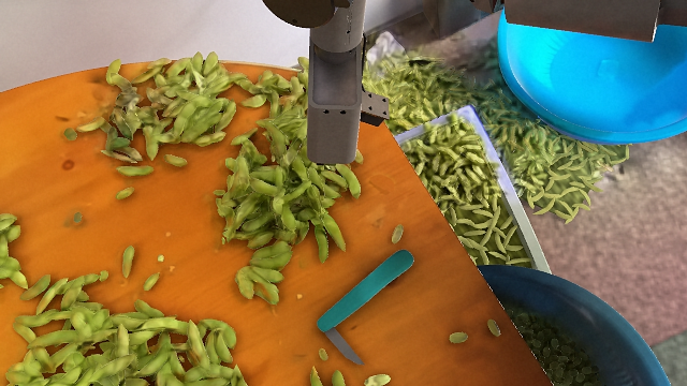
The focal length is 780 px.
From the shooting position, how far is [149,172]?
2.912ft

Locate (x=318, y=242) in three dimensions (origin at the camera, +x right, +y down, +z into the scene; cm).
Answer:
(-2.6, 5.2, 81.5)

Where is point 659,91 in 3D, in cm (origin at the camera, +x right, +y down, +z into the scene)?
(67.2, -21.6, 165.7)

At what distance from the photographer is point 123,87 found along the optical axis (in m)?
0.94

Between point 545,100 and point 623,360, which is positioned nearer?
point 623,360

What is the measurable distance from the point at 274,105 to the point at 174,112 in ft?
0.39

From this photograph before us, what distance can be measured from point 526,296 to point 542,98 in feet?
2.69

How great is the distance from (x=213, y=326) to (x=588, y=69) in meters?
1.20

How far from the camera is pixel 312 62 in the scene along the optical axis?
69.0 cm

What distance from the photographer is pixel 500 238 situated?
1449 millimetres

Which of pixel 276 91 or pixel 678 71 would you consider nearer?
pixel 276 91

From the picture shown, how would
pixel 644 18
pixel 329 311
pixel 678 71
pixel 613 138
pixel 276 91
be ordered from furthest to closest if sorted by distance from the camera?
pixel 678 71 → pixel 613 138 → pixel 276 91 → pixel 329 311 → pixel 644 18

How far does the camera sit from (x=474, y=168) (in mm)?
1478

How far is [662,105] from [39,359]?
4.405 ft

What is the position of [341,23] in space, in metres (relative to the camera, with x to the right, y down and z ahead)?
(-0.001, -0.140, 0.641)

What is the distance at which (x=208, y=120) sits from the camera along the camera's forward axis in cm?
89.2

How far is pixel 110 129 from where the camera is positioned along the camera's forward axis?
0.92 metres

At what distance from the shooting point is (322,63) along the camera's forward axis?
2.265 ft

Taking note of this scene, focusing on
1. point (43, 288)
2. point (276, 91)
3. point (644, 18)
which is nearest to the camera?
point (644, 18)

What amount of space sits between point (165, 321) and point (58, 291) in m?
0.13

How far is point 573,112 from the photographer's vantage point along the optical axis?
5.452 ft

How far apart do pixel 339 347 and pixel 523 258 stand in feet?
2.43

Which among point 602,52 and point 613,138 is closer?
point 613,138
